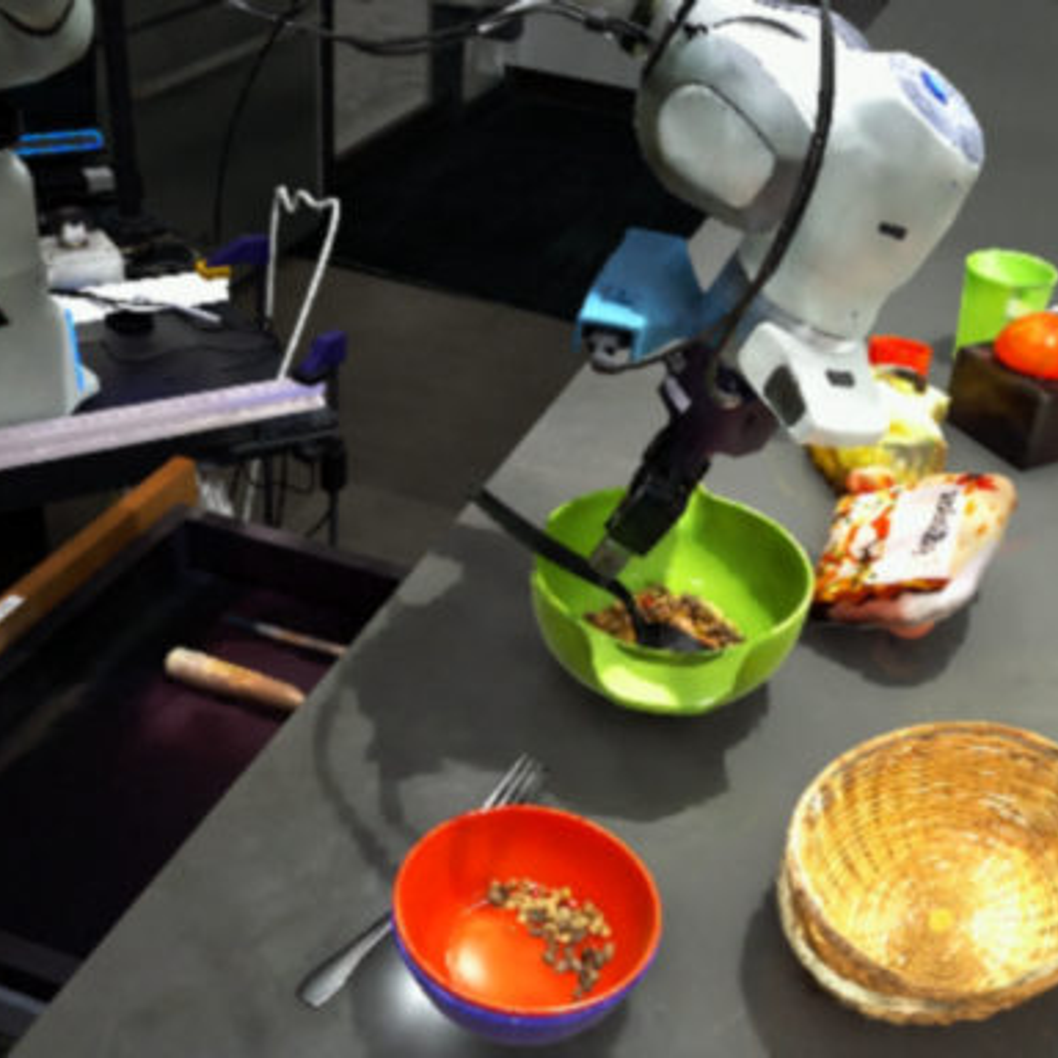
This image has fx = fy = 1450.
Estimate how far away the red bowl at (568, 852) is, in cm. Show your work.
Real size ≈ 13.8 cm
Edge pixels: (393, 910), (661, 910)
Size in the image = 661 − 393 = 268 px
Depth = focal length × real size / size in the image = 1450 × 13.8 / 268 = 74.7 cm
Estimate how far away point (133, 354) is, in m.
1.426
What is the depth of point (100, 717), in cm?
107.5
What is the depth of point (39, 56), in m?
1.127
